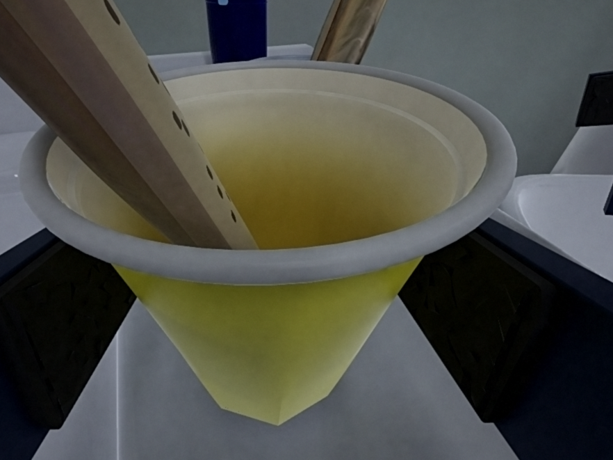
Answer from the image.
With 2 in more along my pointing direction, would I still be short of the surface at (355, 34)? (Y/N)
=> Y.
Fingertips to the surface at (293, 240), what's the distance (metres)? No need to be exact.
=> About 0.02 m.
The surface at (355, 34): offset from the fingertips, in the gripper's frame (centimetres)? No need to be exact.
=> It's 5 cm to the right, 6 cm up and 13 cm forward in the gripper's frame.
